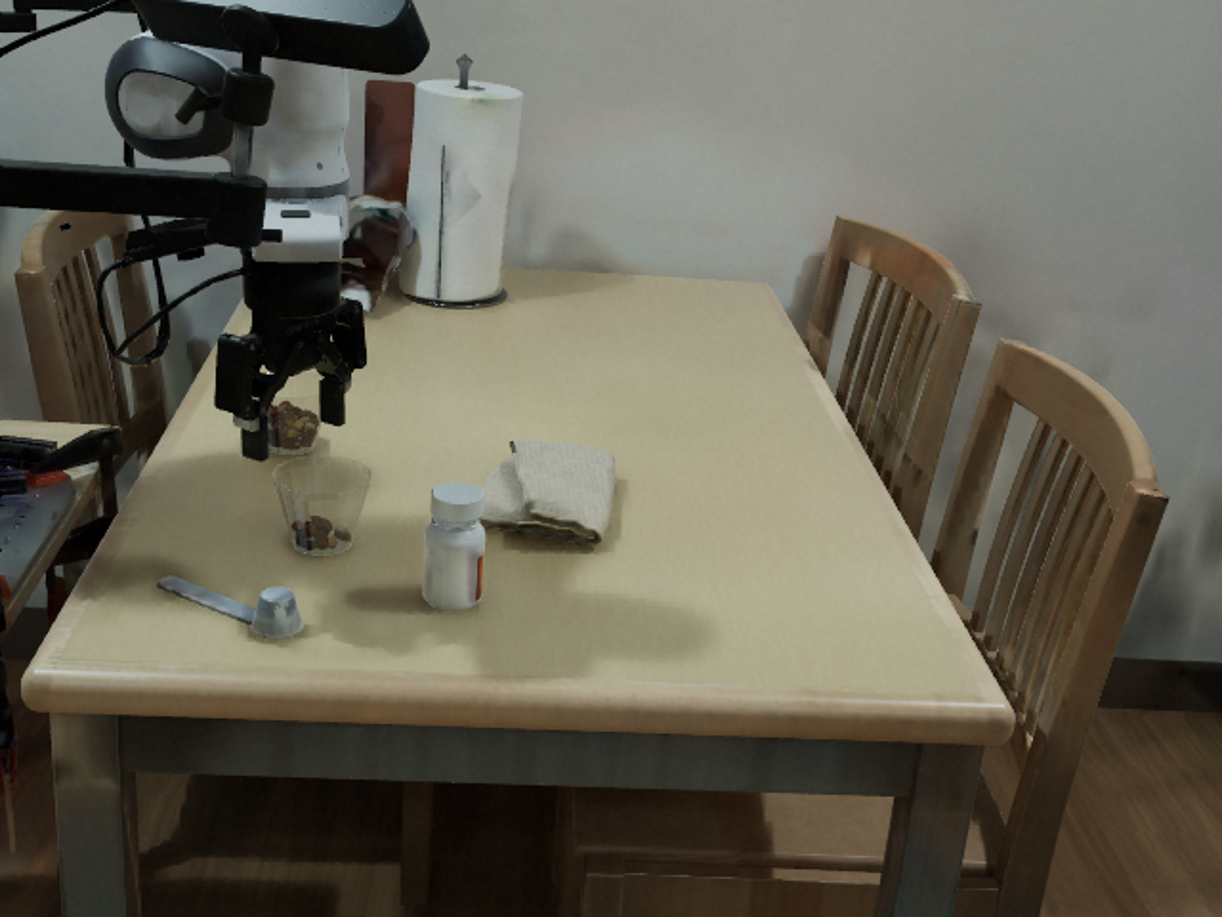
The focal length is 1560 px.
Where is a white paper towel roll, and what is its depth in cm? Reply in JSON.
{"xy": [440, 106], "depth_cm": 203.8}
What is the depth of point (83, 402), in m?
2.01
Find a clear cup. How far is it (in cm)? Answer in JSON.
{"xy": [312, 511], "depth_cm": 135.1}
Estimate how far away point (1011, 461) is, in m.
2.63
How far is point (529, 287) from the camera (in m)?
2.26
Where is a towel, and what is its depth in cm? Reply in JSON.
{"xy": [535, 495], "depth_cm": 147.6}
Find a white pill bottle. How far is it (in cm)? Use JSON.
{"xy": [453, 568], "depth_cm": 128.6}
